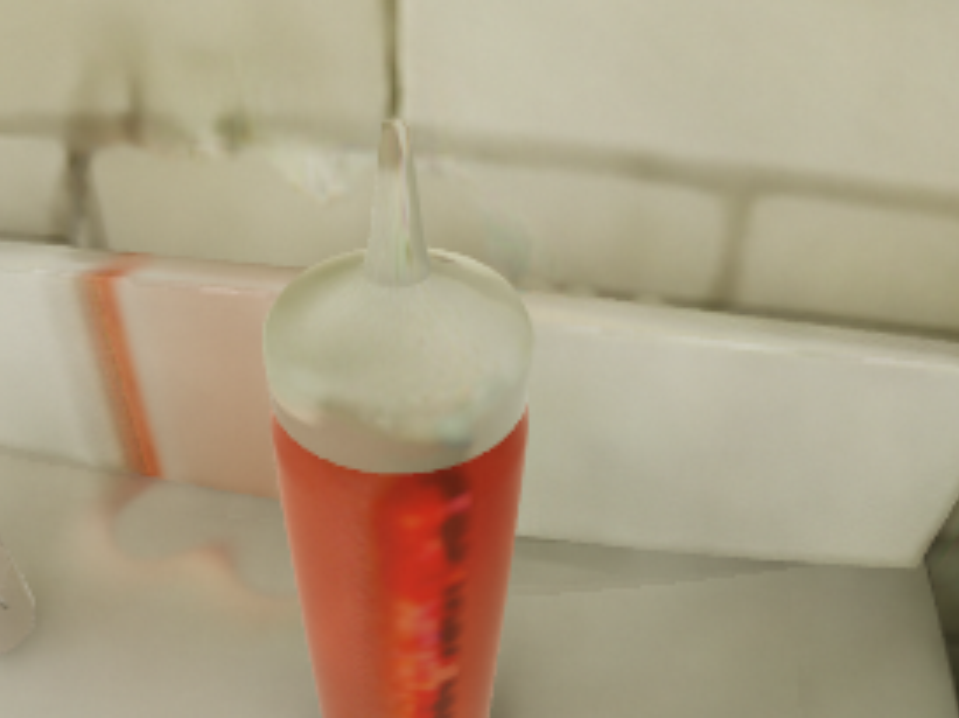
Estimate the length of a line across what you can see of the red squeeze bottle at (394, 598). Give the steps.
True span ≈ 4.7 cm
Edges: (297, 601), (506, 596)
Apparent span = √((506 - 297)² + (601 - 596)²) = 209 px
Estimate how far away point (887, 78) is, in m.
0.199
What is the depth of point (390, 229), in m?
0.135
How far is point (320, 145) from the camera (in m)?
0.249
